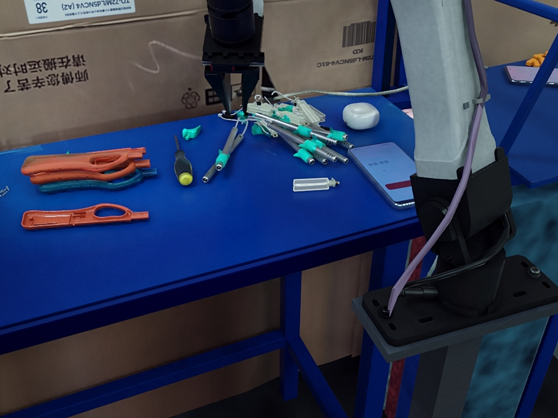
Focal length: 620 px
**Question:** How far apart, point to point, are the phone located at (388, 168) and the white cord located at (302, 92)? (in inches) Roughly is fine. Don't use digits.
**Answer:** Eleven inches.

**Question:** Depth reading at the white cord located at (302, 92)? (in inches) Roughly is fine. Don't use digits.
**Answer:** Forty-two inches.

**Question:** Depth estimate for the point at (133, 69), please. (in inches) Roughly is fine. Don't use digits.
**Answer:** Thirty-seven inches.

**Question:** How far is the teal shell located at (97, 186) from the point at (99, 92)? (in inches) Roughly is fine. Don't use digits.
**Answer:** Seven inches.

